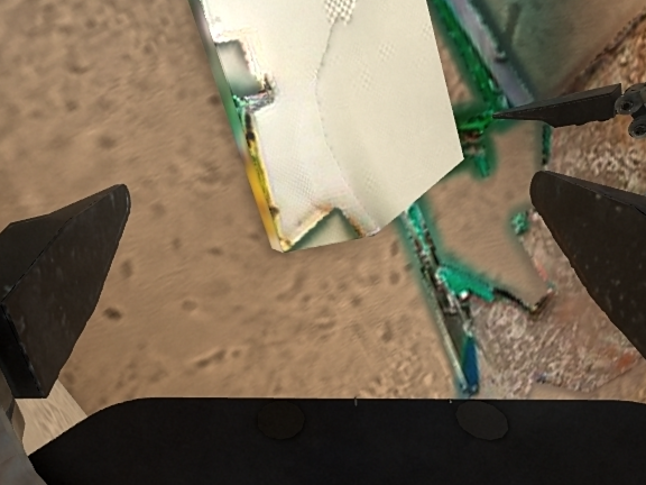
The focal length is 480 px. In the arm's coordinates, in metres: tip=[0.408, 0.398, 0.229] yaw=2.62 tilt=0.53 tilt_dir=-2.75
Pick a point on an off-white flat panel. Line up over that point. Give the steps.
Off-white flat panel: pixel (300, 80)
Where the gripper would land: (210, 181)
Offset right in the picture ≈ 0.050 m
Offset up in the picture ≈ 0.054 m
Picture right, in the arm's axes = (cos(yaw), sin(yaw)) = (cos(2.62), sin(2.62)) = (-0.867, 0.498)
Picture up, in the arm's axes = (-sin(yaw), cos(yaw)) = (-0.498, -0.867)
Move = offset right · picture right + offset up · picture up = 0.050 · (-0.867, 0.498) + 0.054 · (-0.498, -0.867) = (-0.070, -0.022) m
Target = tip + move = (0.408, 0.398) + (-0.070, -0.022) = (0.338, 0.376) m
Length of the move = √((-0.070)² + (-0.022)²) = 0.073 m
Lined up already (within 0.02 m)? 0.073 ≥ 0.02, so no
